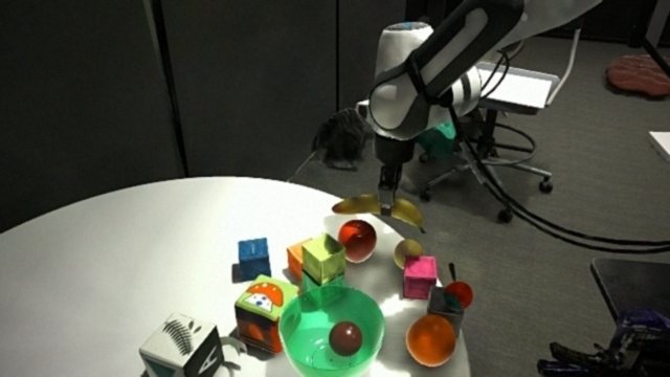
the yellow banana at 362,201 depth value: 87.8 cm
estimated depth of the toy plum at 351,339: 66.3 cm
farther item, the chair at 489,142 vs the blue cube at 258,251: the chair
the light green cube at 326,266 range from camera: 73.8 cm
